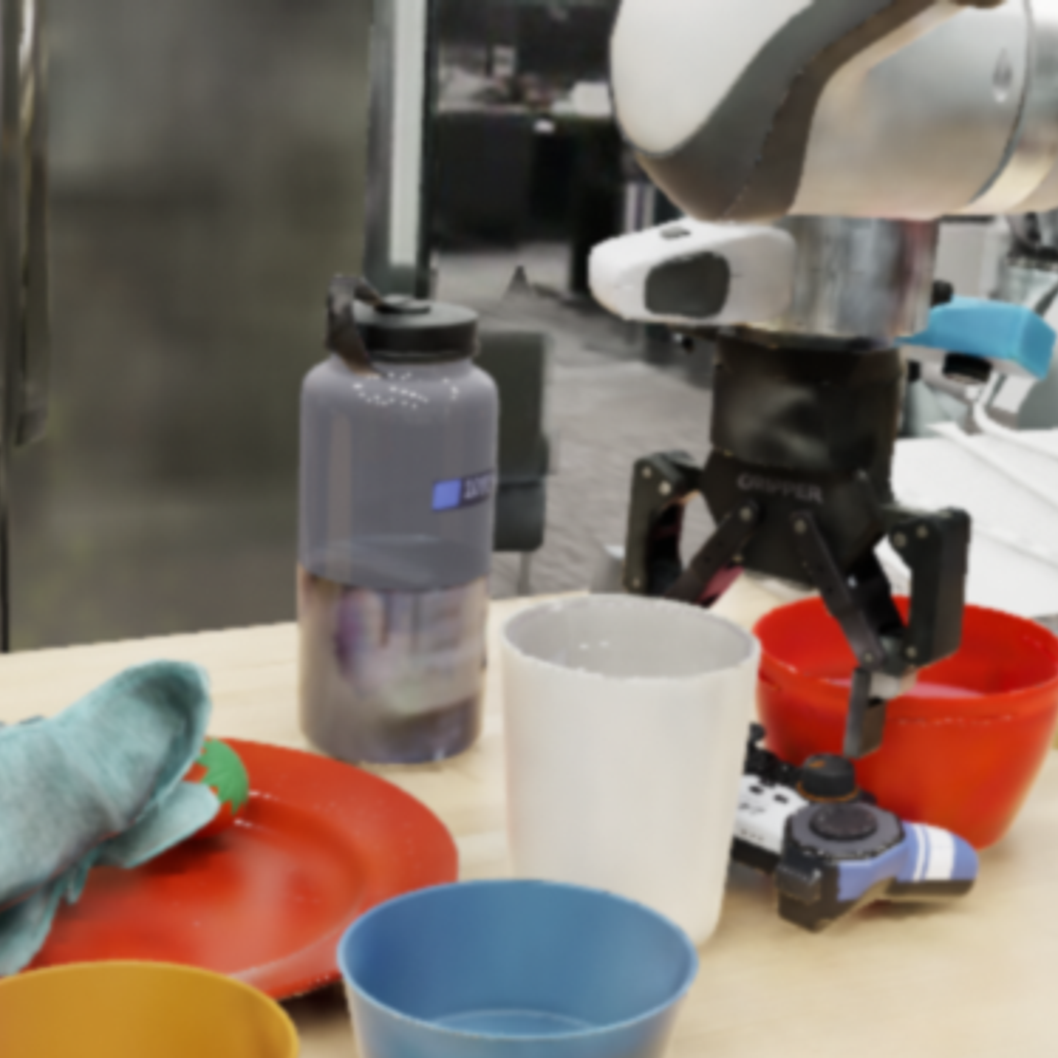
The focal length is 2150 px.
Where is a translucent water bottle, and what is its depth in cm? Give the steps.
Position in the image: (388, 524)
Opposite edges: (392, 763), (400, 365)
Span in the image = √((400 - 392)² + (763 - 365)²) = 398 px
Physical span ≈ 18.2 cm
Distance = focal length × physical span / span in the image = 2150 × 18.2 / 398 = 98.3 cm
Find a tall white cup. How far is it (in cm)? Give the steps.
Position in the image: (671, 782)
Opposite edges: (503, 745), (740, 782)
Span in the image = √((740 - 503)² + (782 - 745)²) = 240 px
Physical span ≈ 9.0 cm
Distance = focal length × physical span / span in the image = 2150 × 9.0 / 240 = 80.6 cm
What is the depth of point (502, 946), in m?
0.762
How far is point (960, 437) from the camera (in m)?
1.332
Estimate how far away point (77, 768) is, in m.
0.811
